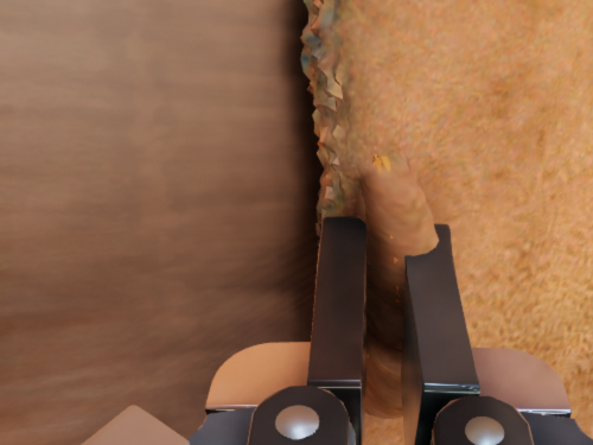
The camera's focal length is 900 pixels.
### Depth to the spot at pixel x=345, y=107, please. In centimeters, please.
12.7

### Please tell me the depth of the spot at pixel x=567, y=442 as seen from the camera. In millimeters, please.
102

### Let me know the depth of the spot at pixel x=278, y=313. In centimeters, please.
15.3

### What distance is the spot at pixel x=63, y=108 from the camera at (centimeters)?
11.6

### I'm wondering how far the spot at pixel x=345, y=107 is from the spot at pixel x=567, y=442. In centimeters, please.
5.4

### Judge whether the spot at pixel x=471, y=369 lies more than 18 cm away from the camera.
No.

